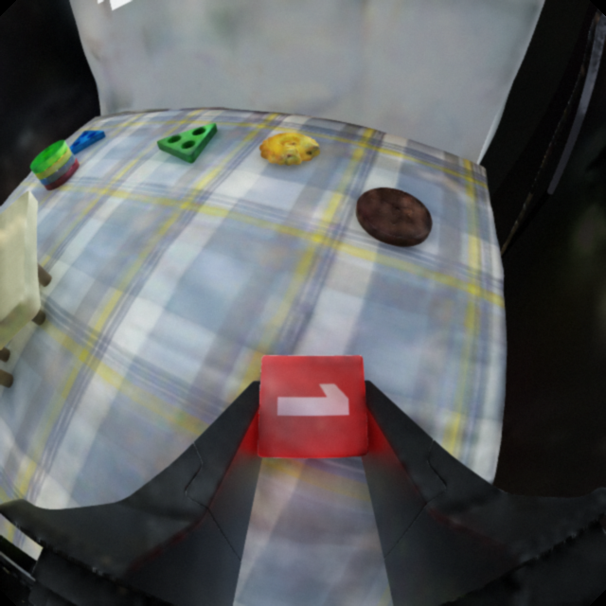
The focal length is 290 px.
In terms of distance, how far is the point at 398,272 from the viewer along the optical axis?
0.460 feet

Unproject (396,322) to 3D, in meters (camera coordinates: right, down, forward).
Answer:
(0.042, 0.009, 0.126)

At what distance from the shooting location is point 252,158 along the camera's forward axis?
18.9 cm

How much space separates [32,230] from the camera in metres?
0.106

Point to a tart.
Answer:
(298, 150)

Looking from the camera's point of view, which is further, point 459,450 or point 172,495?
point 459,450

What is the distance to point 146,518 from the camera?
0.032 metres

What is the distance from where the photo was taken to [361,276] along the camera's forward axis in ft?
0.455

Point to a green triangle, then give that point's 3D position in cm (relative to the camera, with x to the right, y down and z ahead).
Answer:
[184, 148], at (-9.6, -12.5, 19.5)

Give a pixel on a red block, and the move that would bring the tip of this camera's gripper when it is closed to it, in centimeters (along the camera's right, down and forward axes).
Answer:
(308, 393), offset (0.1, -0.5, -1.6)

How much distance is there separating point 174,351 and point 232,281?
0.143ft

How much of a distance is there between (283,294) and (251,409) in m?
0.070

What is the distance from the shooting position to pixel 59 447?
0.093 meters

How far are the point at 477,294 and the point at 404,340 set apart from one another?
53mm

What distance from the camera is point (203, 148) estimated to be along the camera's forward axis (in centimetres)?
19.7

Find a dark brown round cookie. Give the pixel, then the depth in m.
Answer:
(401,222), 0.149 m

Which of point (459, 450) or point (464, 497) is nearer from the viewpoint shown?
point (464, 497)

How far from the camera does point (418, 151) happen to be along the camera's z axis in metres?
0.198

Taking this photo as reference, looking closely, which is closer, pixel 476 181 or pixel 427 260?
pixel 427 260

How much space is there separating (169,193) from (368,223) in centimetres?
13.3

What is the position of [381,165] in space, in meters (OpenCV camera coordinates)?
(0.056, -0.100, 0.186)
